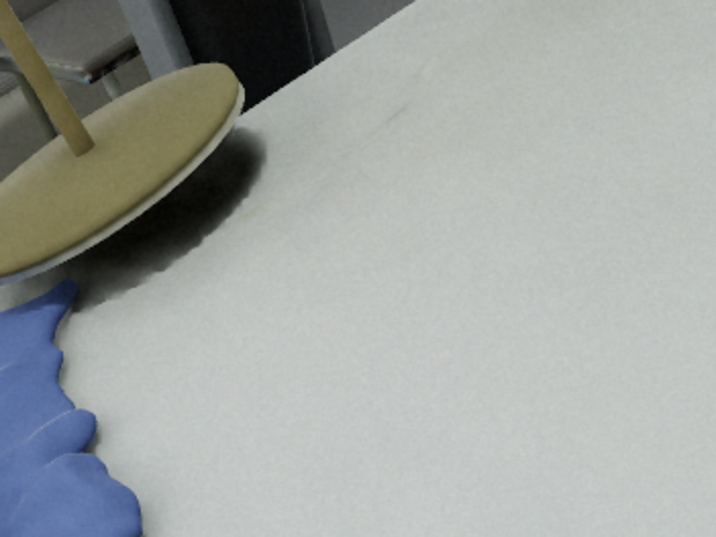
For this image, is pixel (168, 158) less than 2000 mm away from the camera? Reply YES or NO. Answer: YES
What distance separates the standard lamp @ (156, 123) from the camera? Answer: About 1045 mm
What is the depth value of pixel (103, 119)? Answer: About 1144 mm
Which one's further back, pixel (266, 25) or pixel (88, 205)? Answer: Pixel (266, 25)
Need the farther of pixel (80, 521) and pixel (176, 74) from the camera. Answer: Pixel (176, 74)
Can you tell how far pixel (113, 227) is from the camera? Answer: About 958 mm
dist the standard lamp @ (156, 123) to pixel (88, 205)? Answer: About 106 mm
